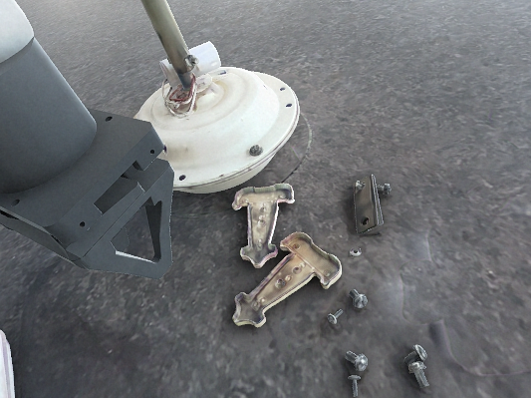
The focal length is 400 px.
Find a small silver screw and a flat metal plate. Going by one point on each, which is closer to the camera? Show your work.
Small silver screw: pixel (362, 360), depth ≈ 26.0 cm
Flat metal plate: pixel (364, 194), depth ≈ 36.2 cm
Comparison: 26.0 < 36.2
Answer: small silver screw
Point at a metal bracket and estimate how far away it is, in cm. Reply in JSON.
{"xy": [254, 306], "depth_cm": 30.7}
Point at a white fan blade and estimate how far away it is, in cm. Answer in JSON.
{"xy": [8, 381], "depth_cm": 29.9}
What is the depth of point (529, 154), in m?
0.37
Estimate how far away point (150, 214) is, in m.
0.23
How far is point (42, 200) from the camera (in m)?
0.17
